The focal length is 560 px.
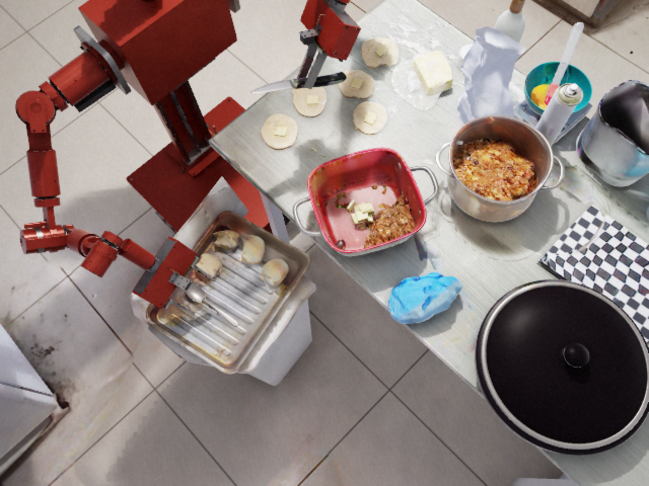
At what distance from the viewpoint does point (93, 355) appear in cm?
227.6

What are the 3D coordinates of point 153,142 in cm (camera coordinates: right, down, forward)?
(-80.8, -47.7, 265.3)

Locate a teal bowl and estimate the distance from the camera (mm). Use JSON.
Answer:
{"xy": [536, 90], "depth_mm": 1475}

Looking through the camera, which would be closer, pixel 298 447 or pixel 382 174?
pixel 382 174

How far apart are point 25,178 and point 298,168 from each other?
1.75 metres

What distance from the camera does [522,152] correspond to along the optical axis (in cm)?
141.8

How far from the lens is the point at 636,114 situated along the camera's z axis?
1.38 metres

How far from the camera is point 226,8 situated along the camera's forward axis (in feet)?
4.72

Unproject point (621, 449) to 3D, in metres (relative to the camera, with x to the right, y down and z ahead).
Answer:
(0.624, 0.434, 1.181)

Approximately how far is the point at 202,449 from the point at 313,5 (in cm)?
164.2

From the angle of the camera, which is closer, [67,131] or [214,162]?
[214,162]

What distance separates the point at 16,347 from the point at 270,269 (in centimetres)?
127.2

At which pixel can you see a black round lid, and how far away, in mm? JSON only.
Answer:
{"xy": [557, 346], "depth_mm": 1167}

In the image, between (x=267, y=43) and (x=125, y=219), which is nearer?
(x=125, y=219)

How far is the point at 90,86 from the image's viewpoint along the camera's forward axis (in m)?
1.35

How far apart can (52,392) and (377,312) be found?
1336 millimetres

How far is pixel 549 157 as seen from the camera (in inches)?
51.43

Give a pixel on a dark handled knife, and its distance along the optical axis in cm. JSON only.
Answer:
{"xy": [282, 86], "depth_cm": 125.9}

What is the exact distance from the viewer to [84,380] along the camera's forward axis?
7.350ft

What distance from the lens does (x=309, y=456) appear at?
2097 millimetres
